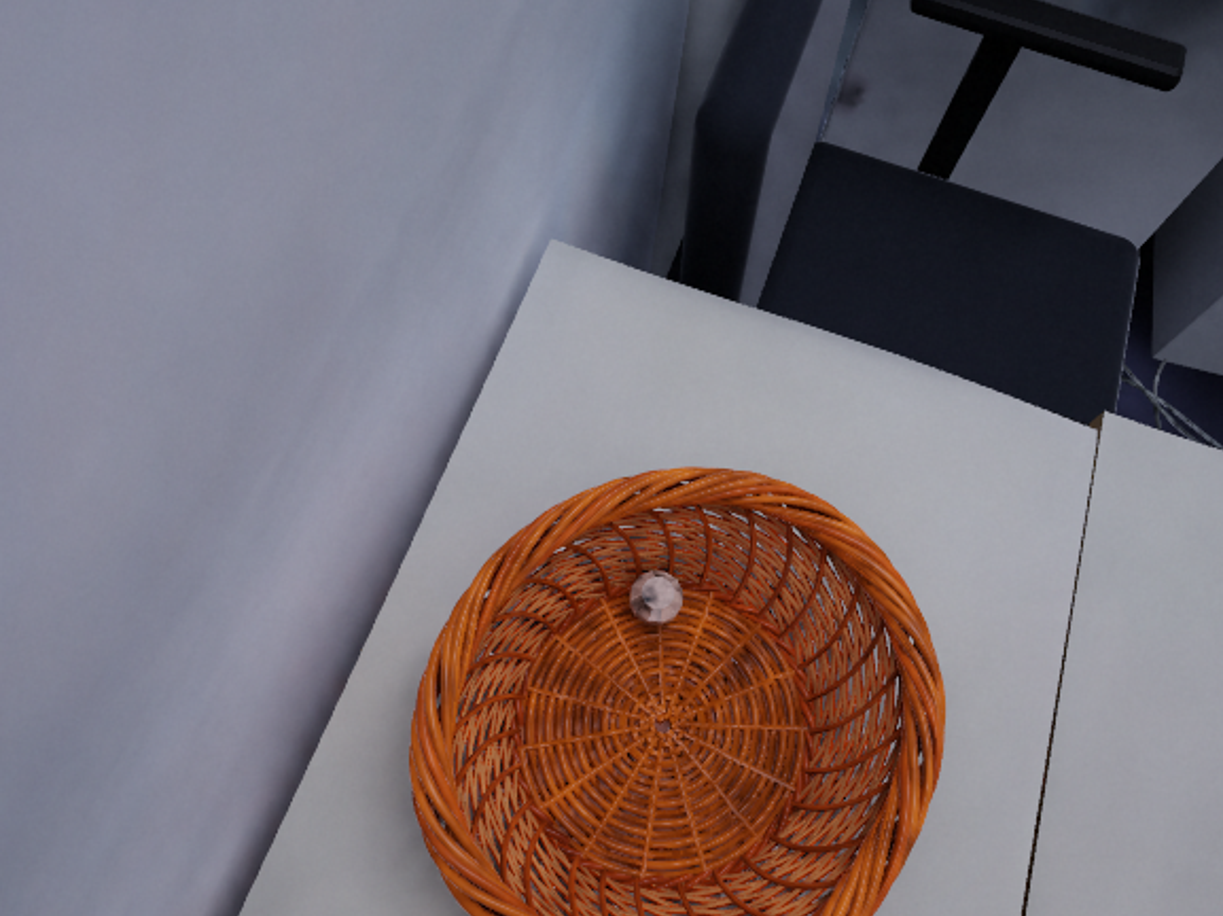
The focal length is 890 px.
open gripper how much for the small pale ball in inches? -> 1.2 in
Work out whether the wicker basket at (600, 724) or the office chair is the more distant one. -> The office chair
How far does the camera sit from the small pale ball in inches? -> 20.5 in
